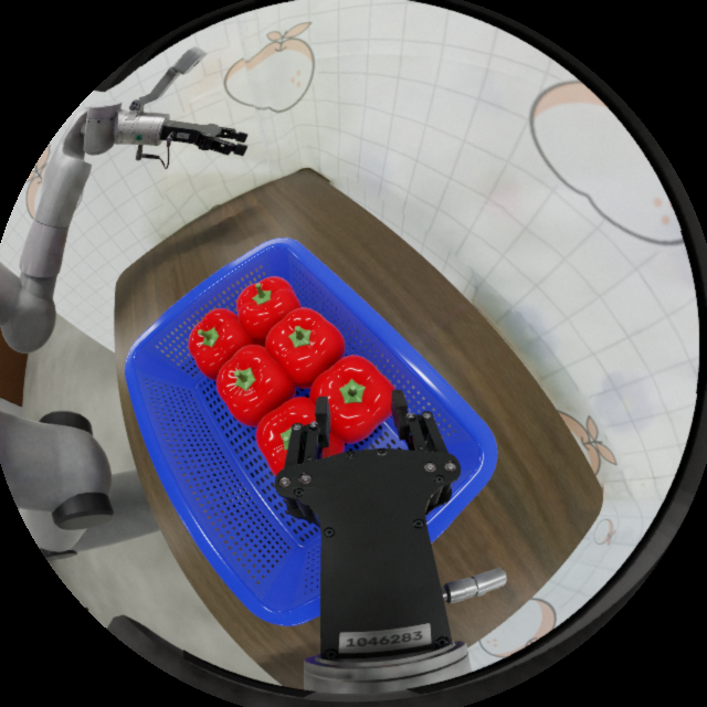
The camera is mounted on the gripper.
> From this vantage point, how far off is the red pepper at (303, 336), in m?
approx. 0.242 metres
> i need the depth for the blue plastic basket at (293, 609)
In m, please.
approx. 0.132 metres
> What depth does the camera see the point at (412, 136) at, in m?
approx. 0.296 metres
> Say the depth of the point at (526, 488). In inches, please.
approx. 10.1 inches
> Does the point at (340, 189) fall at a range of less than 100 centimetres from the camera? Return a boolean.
true
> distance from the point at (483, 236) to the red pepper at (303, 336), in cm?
approx. 31.9 centimetres
